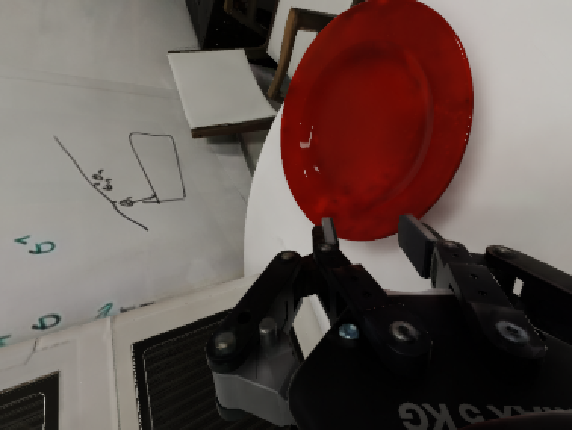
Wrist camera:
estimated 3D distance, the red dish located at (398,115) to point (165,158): 73 centimeters
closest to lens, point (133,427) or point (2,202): point (133,427)
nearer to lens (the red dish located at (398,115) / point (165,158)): the red dish located at (398,115)
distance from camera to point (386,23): 23 centimeters
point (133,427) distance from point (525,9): 50 centimeters
